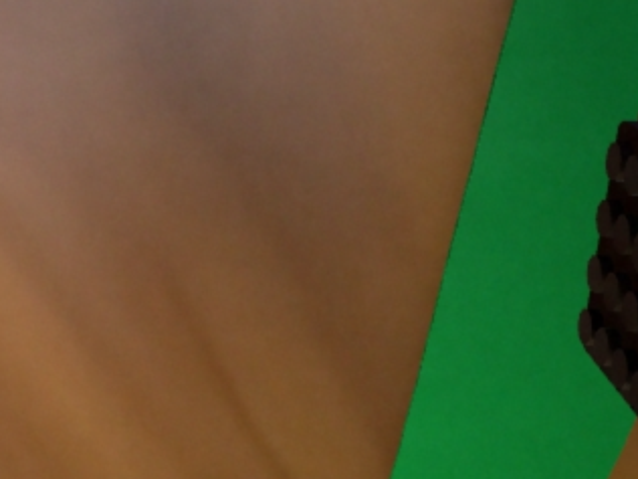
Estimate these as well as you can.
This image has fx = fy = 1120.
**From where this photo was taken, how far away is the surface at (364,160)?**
The surface at (364,160) has a depth from the camera of 8.1 inches.

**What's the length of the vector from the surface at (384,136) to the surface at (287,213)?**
distance from the surface at (384,136) to the surface at (287,213) is roughly 0.9 inches

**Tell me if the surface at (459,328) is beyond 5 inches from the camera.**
Yep.

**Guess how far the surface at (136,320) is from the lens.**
The range from the camera to the surface at (136,320) is 9.0 inches.

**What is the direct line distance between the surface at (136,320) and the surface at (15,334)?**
Measured in 3D, the distance from the surface at (136,320) to the surface at (15,334) is 1.0 inches.

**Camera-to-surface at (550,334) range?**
Measured from the camera, the surface at (550,334) is 9.3 inches away.

